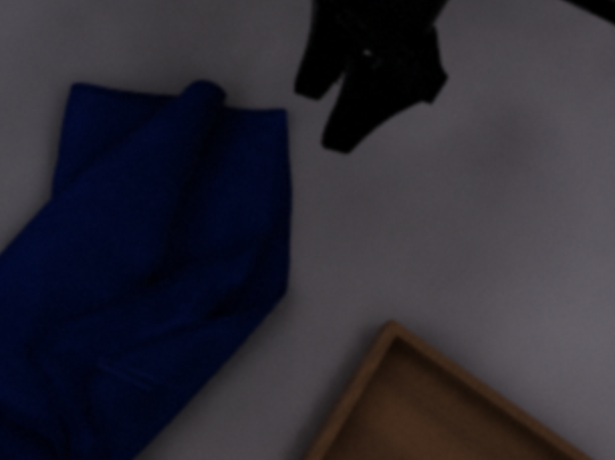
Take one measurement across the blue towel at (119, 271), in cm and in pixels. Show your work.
True size: about 16.6 cm
Edges: (36, 216), (237, 349)
Size in the image = sqrt((237 - 36)^2 + (349 - 216)^2) = 241 px
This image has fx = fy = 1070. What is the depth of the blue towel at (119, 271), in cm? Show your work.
Distance from the camera = focal length * true size / size in the image = 1070 * 16.6 / 241 = 73.7 cm
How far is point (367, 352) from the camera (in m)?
0.755
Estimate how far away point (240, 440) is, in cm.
73.1
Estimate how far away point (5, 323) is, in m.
0.719
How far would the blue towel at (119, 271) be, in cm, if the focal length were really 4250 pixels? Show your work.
Distance from the camera = focal length * true size / size in the image = 4250 * 16.6 / 241 = 292.7 cm
